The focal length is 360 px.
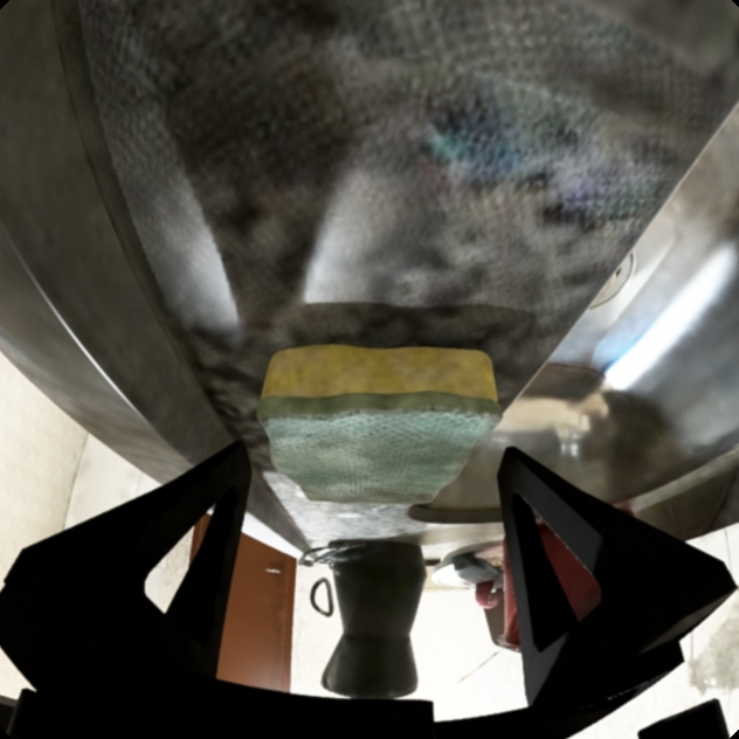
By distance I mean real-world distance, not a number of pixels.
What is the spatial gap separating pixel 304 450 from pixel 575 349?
353mm

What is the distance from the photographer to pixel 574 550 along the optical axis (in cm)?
6.0

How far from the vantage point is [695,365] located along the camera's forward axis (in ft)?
0.830

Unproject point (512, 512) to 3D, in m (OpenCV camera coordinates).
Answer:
(0.042, 0.043, 0.094)

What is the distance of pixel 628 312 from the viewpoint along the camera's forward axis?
0.951 feet

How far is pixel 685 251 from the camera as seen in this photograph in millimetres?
215

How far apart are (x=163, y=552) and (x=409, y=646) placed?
1.909 ft

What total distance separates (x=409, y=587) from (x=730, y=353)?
516 mm

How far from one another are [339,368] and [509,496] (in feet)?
0.210

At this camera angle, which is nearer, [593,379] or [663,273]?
[663,273]

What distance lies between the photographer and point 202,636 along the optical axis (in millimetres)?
69

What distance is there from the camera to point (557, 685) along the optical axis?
0.052 meters

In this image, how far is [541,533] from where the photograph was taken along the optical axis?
374 mm

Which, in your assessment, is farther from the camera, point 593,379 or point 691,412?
point 593,379

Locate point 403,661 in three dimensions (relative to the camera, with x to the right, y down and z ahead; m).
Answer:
(0.053, 0.456, 0.423)

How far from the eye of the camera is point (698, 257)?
8.42 inches

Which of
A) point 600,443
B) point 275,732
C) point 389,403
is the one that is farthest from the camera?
point 600,443

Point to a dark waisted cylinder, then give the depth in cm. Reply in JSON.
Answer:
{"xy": [387, 664], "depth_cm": 40.9}
